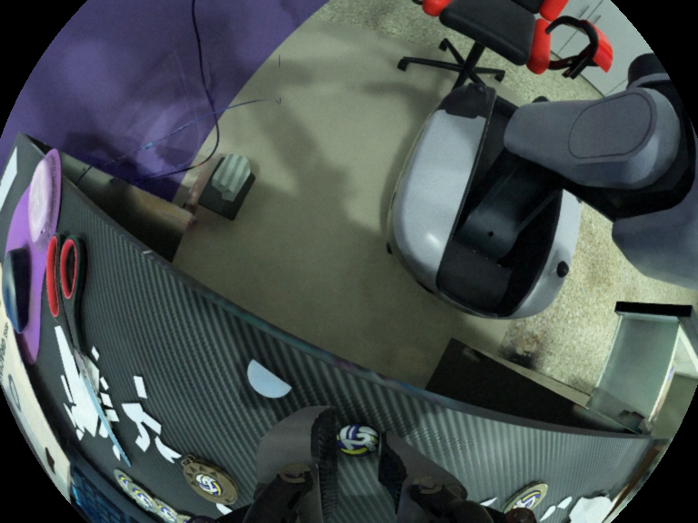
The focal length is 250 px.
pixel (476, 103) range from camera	57.2 centimeters
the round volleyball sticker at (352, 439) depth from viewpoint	10.0 centimeters
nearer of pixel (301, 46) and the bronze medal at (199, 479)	The bronze medal at (199, 479)
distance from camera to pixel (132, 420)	10.2 centimeters
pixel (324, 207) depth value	92.9 centimeters
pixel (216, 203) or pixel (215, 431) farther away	Pixel (216, 203)
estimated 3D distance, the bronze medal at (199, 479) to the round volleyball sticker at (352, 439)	10.5 centimeters
